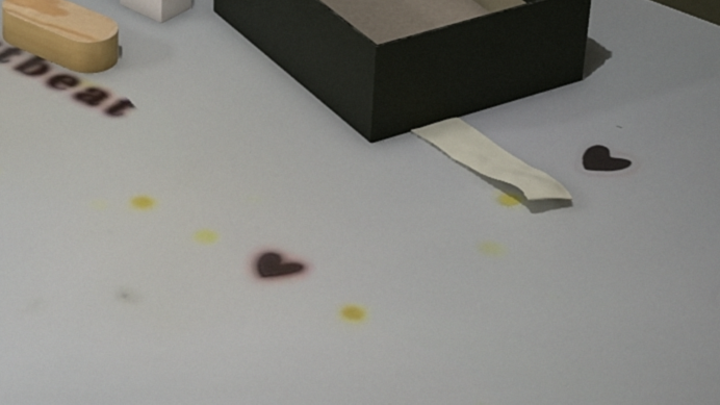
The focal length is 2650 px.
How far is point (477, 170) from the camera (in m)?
1.590
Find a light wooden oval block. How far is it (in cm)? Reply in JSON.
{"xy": [23, 22], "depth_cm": 170.2}
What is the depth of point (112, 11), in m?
1.761
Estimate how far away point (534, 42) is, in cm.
165.8
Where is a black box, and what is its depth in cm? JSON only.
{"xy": [402, 2], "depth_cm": 177.9}
